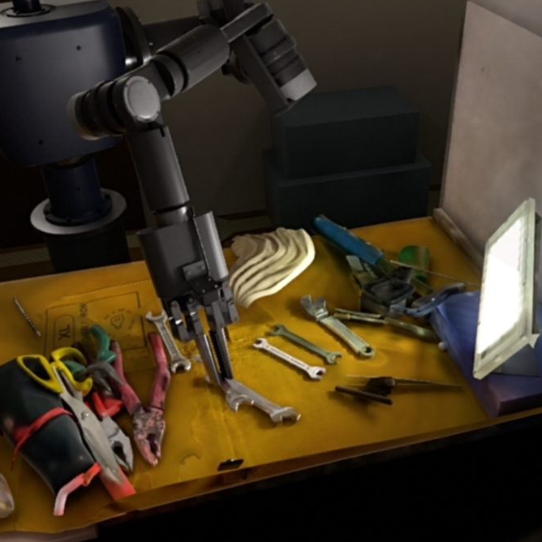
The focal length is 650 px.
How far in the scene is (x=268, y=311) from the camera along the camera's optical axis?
3.211 ft

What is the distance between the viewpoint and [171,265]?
75.4 centimetres

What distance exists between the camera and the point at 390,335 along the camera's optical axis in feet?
3.011

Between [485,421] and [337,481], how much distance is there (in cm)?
18.8

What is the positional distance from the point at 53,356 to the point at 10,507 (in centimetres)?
20.7

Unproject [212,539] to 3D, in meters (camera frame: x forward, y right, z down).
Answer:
(0.779, -0.067, 0.315)

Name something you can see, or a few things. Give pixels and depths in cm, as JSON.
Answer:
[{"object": "led floodlight", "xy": [514, 320], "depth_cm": 73.2}, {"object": "beige cloth sheet", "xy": [274, 260], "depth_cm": 102.8}]

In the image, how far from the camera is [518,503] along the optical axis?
0.887 metres

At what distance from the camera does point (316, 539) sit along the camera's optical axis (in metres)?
0.826

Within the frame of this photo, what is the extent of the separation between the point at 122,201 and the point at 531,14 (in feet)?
2.872

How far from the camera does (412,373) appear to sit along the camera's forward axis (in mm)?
854

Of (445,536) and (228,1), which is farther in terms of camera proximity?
(228,1)

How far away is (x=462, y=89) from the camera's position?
39.99 inches

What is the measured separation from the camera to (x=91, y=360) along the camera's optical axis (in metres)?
0.892

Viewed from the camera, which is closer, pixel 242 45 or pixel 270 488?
pixel 270 488

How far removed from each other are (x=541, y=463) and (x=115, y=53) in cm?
94.4

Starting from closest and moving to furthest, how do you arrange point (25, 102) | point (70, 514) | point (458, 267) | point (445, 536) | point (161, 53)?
1. point (70, 514)
2. point (161, 53)
3. point (445, 536)
4. point (458, 267)
5. point (25, 102)

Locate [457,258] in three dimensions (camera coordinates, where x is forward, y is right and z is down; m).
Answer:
(1.063, 0.310, -0.021)
